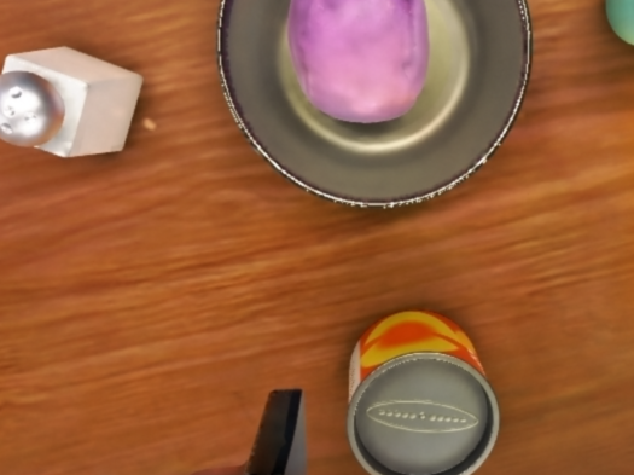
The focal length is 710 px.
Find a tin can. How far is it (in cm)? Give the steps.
Position in the image: (414, 323)
Edges: (350, 360), (469, 339)
Size in pixels = sqrt((469 - 350)**2 + (360 - 339)**2) = 121 px
Physical size ~ 5.7 cm
Depth = focal length * physical size / size in pixels = 710 * 5.7 / 121 = 33.4 cm
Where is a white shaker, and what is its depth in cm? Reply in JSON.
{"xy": [27, 98], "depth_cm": 23.7}
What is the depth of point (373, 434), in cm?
31.2
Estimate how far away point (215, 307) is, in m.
0.342
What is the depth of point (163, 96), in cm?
31.5
